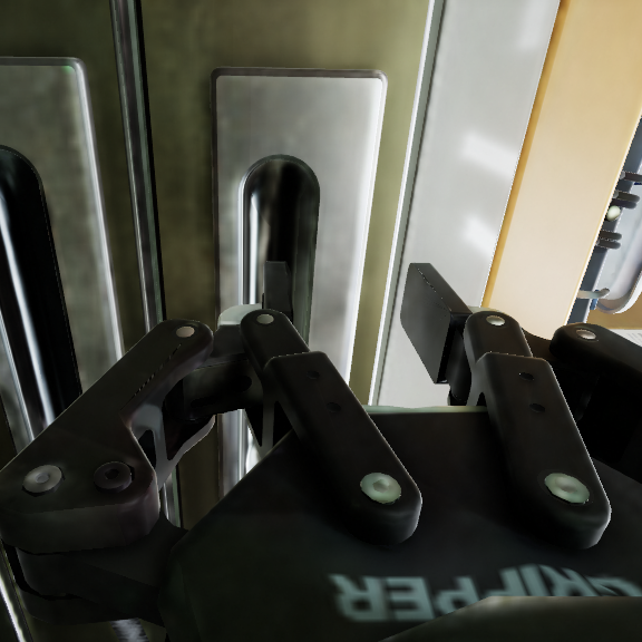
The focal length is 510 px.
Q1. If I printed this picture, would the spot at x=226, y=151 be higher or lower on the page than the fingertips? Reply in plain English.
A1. The spot at x=226, y=151 is higher in the picture.

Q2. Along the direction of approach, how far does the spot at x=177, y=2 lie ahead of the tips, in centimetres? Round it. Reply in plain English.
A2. Only counting the approach direction, the spot at x=177, y=2 is forward of the fingertip plane by 2 cm.

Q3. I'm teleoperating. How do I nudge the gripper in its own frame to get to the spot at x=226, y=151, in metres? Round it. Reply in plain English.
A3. In the end effector's frame, the offset from the fingertips to the spot at x=226, y=151 is 0.04 m to the left, 0.04 m up and 0.01 m forward.

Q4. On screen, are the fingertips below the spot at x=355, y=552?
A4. No.

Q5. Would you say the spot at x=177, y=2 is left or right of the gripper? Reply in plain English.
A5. Relative to the end effector, the spot at x=177, y=2 falls on the left.

